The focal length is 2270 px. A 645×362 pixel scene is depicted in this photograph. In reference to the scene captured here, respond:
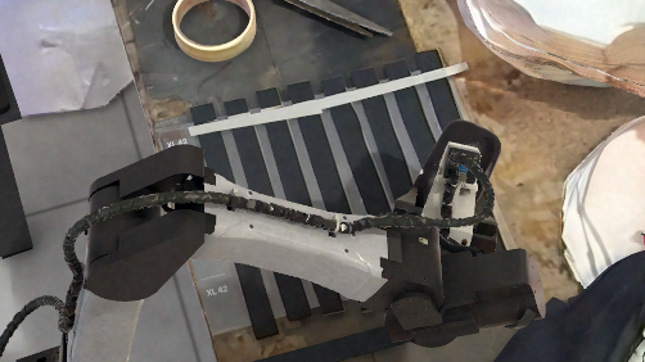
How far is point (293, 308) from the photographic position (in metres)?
2.312

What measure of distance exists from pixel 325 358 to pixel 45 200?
0.702 metres

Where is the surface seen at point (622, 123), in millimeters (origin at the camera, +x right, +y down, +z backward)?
(320, -61, -2426)

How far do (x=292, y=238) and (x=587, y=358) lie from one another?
47.2 centimetres

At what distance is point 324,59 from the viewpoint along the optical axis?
248.5 cm

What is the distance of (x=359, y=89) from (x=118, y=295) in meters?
0.610

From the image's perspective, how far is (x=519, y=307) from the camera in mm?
2001

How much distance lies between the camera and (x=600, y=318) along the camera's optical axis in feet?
7.452

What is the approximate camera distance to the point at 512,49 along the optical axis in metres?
2.339

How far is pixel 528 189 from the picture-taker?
7.828 feet

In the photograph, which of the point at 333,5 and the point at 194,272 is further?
the point at 333,5

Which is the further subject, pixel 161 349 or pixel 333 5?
pixel 161 349

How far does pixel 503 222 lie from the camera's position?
2.363m

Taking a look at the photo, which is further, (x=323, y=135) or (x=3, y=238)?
(x=3, y=238)

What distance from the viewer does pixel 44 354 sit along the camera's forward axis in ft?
7.469

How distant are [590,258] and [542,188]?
108 millimetres

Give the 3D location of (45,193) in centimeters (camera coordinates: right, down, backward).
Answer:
(-35.1, 1.5, -287.6)
